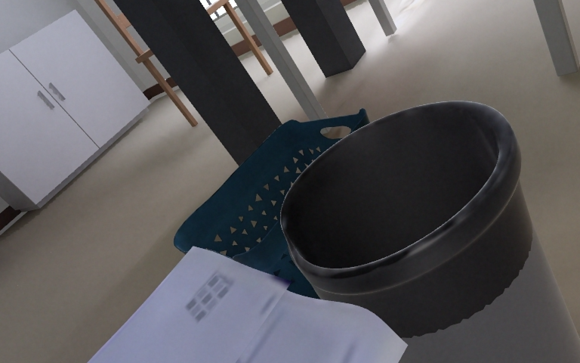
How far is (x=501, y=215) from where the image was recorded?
34.6 centimetres

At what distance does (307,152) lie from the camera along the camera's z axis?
3.186ft

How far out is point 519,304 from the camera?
1.268 feet

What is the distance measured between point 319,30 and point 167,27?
27.72 inches

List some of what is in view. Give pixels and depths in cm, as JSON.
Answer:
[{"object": "wooden chair", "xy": [121, 19], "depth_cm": 224.4}]

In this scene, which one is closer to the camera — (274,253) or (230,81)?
(274,253)

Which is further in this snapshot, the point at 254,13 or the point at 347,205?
the point at 254,13

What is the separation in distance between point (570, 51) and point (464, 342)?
79.3cm

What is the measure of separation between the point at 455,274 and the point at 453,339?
0.075 meters

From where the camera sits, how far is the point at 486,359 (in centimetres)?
39.6

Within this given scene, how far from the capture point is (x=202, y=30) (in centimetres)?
126.2

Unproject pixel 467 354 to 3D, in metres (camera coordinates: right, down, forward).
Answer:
(0.155, 0.151, 0.392)

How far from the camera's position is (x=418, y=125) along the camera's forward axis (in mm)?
501

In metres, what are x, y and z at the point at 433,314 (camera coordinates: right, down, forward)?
(0.118, 0.108, 0.365)

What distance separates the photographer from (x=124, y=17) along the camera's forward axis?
2257 mm

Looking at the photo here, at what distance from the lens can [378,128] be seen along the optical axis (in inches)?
20.61

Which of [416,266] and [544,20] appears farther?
[544,20]

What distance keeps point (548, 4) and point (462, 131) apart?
1.990ft
